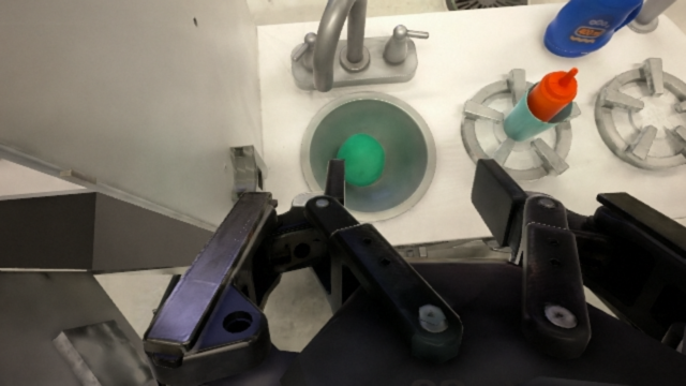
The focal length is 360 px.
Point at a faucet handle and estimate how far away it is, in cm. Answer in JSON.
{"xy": [393, 43], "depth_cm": 42.1}
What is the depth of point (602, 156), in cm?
44.5
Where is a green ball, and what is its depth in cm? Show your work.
Position in the image: (359, 154)
Edge pixels: (353, 135), (371, 183)
Span in the image = √((371 - 353)² + (183 - 135)²) = 51 px
Actual span ≈ 6.5 cm
Distance = focal length × actual span / span in the image = 360 × 6.5 / 51 = 45.9 cm
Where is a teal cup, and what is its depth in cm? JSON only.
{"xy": [520, 118], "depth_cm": 39.2}
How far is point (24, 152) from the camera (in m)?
0.095
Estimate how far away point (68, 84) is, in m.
0.114
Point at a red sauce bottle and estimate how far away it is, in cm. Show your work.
Position in the image: (534, 98)
Edge pixels: (530, 91), (556, 114)
Span in the image = √((556 - 530)² + (114 - 91)²) = 35 px
Actual span ≈ 3.4 cm
Distance = focal length × actual span / span in the image = 360 × 3.4 / 35 = 35.0 cm
